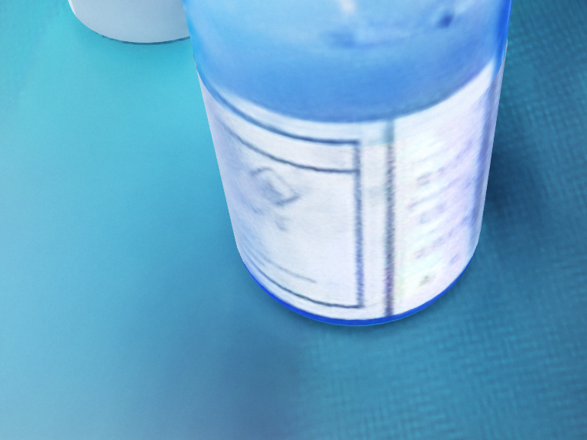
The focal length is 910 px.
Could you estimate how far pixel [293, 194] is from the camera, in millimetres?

161

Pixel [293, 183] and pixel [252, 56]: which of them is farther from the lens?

pixel [293, 183]

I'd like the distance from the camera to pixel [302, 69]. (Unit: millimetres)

135

